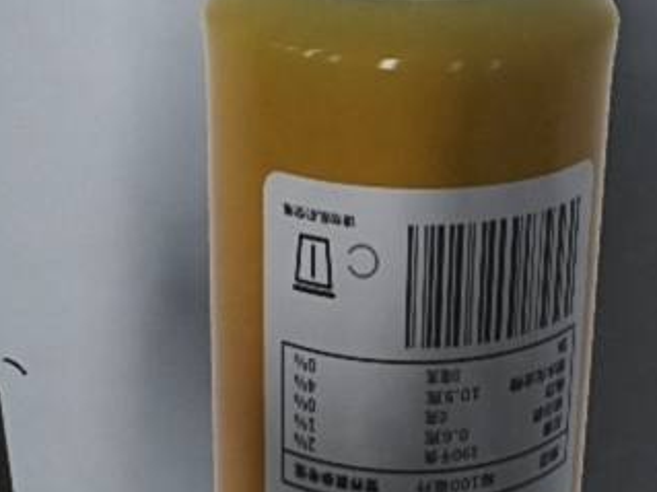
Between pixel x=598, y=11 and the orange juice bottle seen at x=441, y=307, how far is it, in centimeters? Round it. roughly 4 cm
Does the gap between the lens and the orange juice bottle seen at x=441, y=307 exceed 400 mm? nope
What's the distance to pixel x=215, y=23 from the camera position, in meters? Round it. roughly 0.17 m
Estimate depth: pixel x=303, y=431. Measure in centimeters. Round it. roughly 17 cm
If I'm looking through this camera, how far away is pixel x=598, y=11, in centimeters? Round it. roughly 16 cm
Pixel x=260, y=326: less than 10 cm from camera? nope
